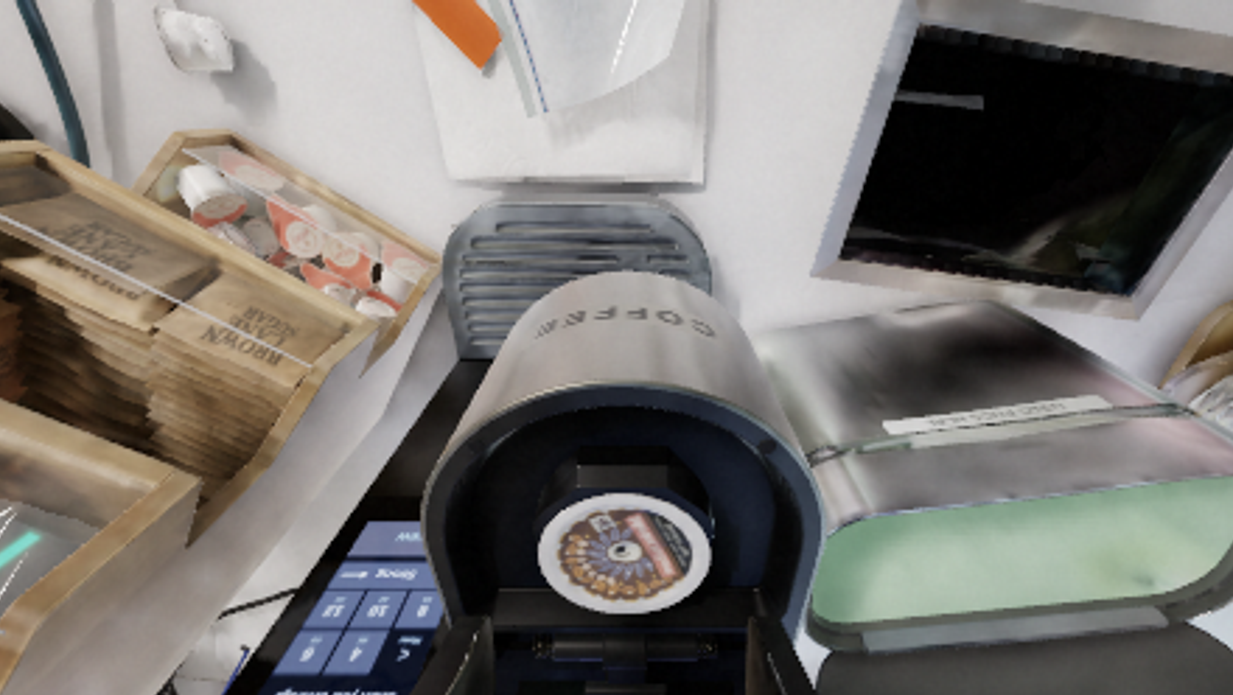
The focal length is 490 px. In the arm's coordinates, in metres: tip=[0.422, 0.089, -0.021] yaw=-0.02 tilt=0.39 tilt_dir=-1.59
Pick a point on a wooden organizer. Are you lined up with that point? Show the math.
Wooden organizer: pixel (57, 567)
Spot straight below the gripper: (622, 533)
Error right in the image: about -0.146 m
Error up in the image: about 0.004 m
Image right, in the arm's axes = (cos(yaw), sin(yaw)) = (cos(-0.02), sin(-0.02)) = (1.000, -0.020)
Image up, in the arm's axes = (-sin(yaw), cos(yaw)) = (0.020, 1.000)
Move = error right * image right + error up * image up = -0.146 * (1.000, -0.020) + 0.004 * (0.020, 1.000) = (-0.146, 0.007) m
Target = tip + move = (0.422, 0.089) + (-0.146, 0.007) = (0.276, 0.096) m
Length of the move = sqrt((-0.146)^2 + 0.007^2) = 0.146 m
Lined up (within 0.02 m)? 0.146 >= 0.02, so no
